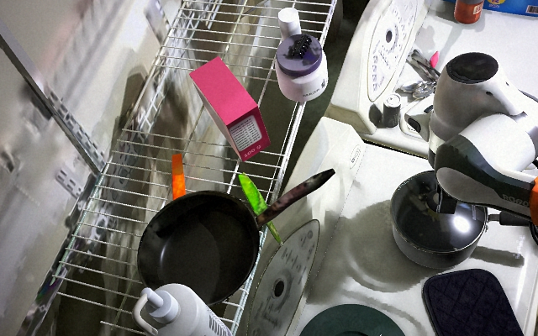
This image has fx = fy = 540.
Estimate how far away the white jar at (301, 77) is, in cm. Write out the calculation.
Physical span: about 9.6 cm
Edges: (278, 82), (327, 72)
Apparent span = sqrt((327 - 278)^2 + (82 - 72)^2) = 50 px
Depth = focal length * physical span / apparent span = 540 * 9.6 / 50 = 103.7 cm
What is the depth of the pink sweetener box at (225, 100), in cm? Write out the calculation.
Physical span: about 18.9 cm
Edges: (201, 66), (262, 150)
Apparent span = sqrt((262 - 201)^2 + (150 - 66)^2) = 104 px
Depth = focal length * physical span / apparent span = 540 * 18.9 / 104 = 98.1 cm
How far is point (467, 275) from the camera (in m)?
1.147
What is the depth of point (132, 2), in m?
1.087
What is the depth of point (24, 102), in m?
0.849
